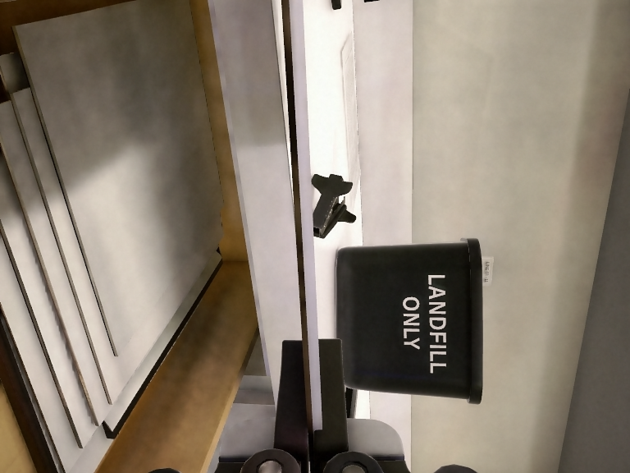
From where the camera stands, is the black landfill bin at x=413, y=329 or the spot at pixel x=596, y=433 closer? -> The black landfill bin at x=413, y=329.
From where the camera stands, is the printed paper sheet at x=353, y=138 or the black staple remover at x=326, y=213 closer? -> The black staple remover.
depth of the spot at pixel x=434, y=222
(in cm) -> 107.4 cm.
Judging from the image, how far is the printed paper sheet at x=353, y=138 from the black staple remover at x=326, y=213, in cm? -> 42.1 cm.
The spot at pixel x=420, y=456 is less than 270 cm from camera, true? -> Yes.
